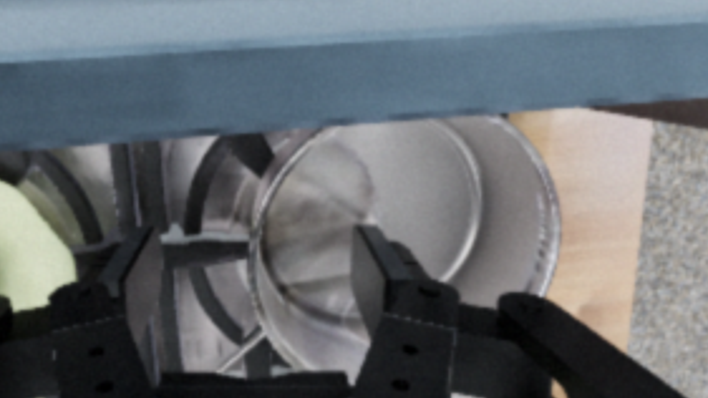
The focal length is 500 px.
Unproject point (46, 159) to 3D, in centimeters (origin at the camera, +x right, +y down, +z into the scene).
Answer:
(-10.1, -1.2, 14.8)

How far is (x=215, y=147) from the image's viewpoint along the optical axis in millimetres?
164

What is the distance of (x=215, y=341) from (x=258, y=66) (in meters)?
0.197

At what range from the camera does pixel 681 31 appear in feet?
0.098

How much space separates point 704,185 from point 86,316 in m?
1.098

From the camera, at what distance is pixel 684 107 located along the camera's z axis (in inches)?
6.54

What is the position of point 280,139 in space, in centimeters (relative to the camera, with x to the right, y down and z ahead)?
(-2.9, -2.3, 18.5)

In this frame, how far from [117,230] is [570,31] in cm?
17.6

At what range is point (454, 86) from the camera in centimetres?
2.7

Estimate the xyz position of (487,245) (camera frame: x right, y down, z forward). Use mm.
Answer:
(45, 15, 194)

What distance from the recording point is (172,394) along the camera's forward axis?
77 mm

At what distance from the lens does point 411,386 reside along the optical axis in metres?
0.077

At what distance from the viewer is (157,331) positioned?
194mm

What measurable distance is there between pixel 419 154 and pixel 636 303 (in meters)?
0.984

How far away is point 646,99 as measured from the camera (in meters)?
0.031

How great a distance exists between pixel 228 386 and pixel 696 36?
0.074 metres

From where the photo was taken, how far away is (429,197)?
0.188m
